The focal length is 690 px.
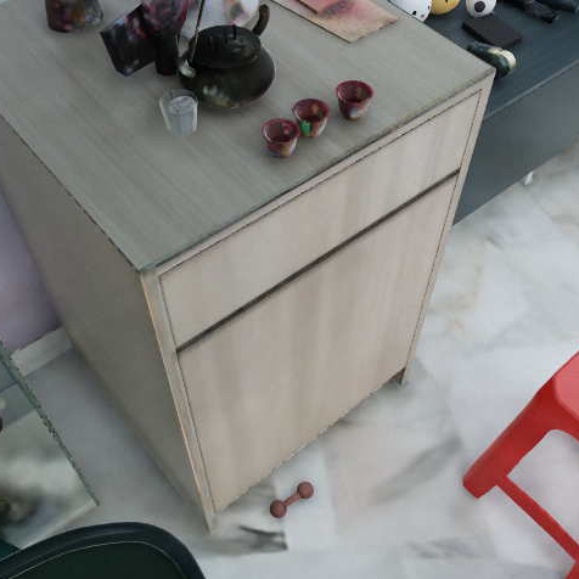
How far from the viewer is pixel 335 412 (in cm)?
150.8

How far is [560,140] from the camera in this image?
6.022ft

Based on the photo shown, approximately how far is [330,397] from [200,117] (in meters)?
0.709

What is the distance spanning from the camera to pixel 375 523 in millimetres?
1500

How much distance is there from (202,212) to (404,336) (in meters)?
0.784

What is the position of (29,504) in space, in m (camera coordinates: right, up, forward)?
(-0.552, -0.458, 1.488)

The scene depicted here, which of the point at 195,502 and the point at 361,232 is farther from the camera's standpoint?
the point at 195,502

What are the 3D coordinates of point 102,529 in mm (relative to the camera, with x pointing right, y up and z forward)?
(-201, -259, 749)

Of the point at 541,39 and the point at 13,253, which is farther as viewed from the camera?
the point at 541,39

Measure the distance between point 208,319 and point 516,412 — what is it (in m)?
1.034

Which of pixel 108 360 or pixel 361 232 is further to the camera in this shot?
pixel 108 360

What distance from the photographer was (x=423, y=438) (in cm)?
162.1

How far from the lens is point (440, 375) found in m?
1.725

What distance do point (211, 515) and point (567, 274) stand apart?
3.920ft

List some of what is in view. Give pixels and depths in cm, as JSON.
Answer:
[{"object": "flat black block", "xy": [488, 26], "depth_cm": 161.7}, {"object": "mottled statuette", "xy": [69, 1], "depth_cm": 99.2}, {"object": "cabinet", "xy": [270, 237], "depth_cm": 88.5}]

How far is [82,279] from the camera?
107.6 centimetres

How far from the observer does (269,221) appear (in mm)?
860

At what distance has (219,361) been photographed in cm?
100.9
